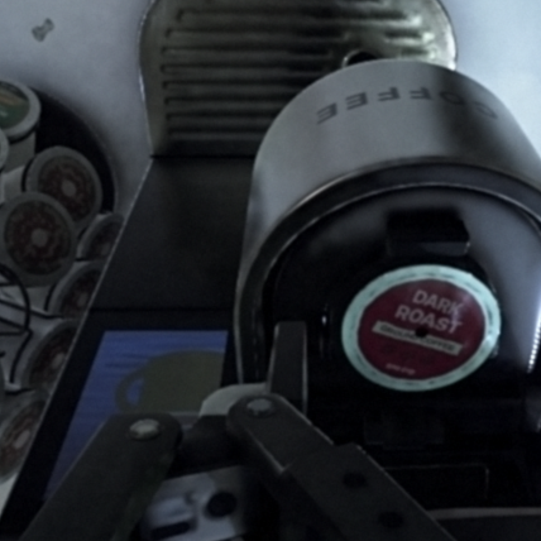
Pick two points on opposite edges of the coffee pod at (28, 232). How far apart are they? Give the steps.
Actual size ≈ 4.9 cm
Edge pixels: (1, 208), (70, 268)
Apparent size = √((70 - 1)² + (268 - 208)²) = 91 px
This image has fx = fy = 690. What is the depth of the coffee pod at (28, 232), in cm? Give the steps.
Depth = focal length × actual size / apparent size = 690 × 4.9 / 91 = 37.2 cm
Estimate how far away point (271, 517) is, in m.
0.119
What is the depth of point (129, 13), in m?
0.444
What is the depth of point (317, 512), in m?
0.089
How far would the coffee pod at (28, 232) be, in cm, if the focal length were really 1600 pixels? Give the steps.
Depth = focal length × actual size / apparent size = 1600 × 4.9 / 91 = 86.2 cm
